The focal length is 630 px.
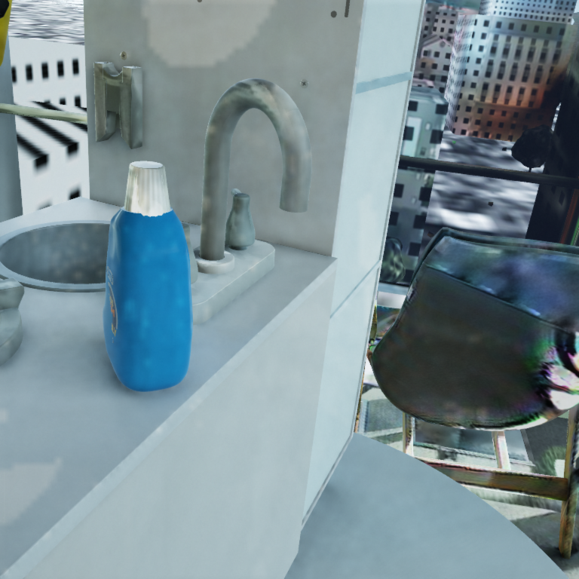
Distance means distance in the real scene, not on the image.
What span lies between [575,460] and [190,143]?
5.574ft

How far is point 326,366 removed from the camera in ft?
2.354

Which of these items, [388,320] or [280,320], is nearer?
[280,320]

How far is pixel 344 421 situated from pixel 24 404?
24.20 inches

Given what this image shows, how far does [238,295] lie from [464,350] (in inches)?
48.51

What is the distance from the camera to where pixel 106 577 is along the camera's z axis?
329 millimetres

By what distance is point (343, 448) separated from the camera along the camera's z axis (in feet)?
3.071

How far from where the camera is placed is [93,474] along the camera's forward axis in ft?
0.994

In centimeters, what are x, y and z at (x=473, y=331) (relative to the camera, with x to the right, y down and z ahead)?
(45.4, 10.4, 156.0)

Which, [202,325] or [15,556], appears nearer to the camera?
[15,556]

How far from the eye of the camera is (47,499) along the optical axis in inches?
11.24

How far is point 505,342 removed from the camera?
1.565 m

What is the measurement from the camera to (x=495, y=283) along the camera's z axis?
57.96 inches

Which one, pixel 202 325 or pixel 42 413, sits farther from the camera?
pixel 202 325

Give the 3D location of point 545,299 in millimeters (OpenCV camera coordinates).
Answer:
(600, 24, 1478)

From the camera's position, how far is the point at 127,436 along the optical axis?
33.1cm

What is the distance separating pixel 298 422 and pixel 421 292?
3.097 ft
